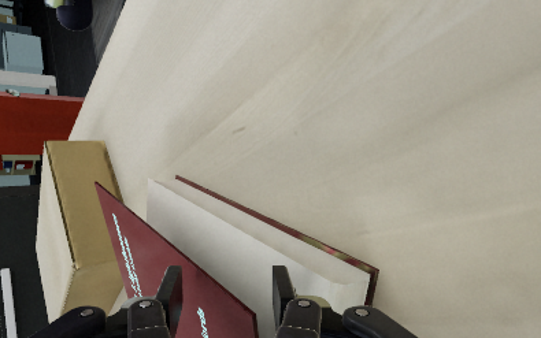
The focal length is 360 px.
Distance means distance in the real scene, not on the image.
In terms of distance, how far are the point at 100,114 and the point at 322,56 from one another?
471 millimetres

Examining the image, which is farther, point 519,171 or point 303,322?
point 519,171

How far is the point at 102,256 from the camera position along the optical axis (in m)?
0.439

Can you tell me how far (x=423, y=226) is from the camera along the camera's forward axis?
0.181 meters

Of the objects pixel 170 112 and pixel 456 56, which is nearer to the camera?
pixel 456 56

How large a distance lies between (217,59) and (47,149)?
34.6cm

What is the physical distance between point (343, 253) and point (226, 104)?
6.25 inches

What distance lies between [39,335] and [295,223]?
17.1cm

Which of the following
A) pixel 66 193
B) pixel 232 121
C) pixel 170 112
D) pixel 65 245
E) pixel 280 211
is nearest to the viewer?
pixel 280 211

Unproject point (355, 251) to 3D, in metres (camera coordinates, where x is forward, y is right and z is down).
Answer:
(0.210, 0.048, 0.048)

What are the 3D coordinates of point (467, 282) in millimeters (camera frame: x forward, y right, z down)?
(166, 87, 51)

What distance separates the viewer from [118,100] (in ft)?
1.669

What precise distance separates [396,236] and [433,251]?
19 millimetres

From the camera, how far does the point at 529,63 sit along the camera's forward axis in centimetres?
15.1

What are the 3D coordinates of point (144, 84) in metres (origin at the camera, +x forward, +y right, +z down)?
(0.434, -0.154, -0.102)

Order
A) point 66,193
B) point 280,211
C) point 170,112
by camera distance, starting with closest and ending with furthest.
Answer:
point 280,211, point 170,112, point 66,193

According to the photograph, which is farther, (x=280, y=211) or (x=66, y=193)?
(x=66, y=193)

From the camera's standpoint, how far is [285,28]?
0.819ft

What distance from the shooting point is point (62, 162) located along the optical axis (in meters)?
0.503

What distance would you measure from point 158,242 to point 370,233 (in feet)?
0.411

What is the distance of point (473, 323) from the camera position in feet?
0.539

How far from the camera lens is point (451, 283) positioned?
171mm

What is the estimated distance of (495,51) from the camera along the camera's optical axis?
16.0 cm
